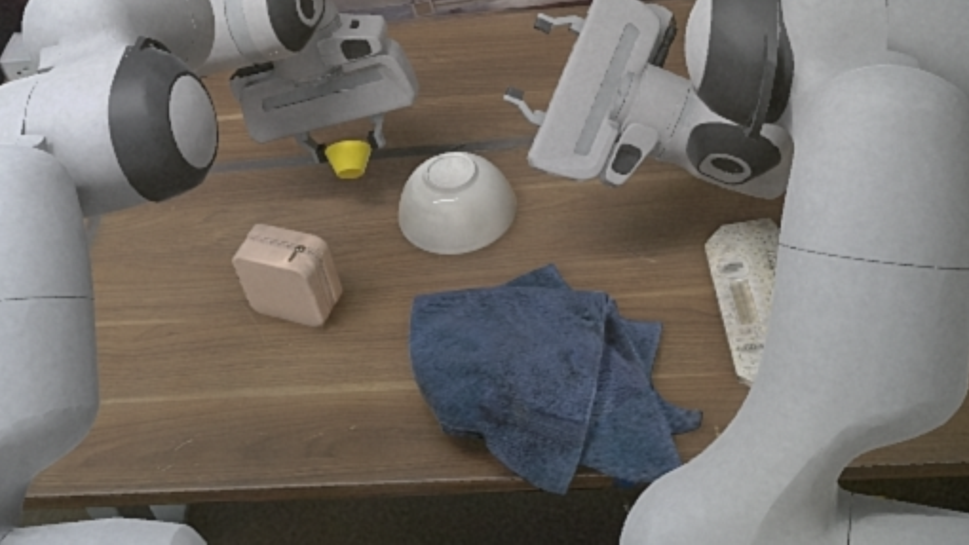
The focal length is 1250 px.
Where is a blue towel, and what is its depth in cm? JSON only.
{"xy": [468, 356], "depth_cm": 121.0}
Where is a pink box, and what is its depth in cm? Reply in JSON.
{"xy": [272, 285], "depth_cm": 133.3}
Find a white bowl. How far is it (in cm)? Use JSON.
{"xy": [447, 217], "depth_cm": 139.6}
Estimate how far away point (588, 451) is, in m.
1.181
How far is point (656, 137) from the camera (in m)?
1.234
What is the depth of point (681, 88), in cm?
124.2
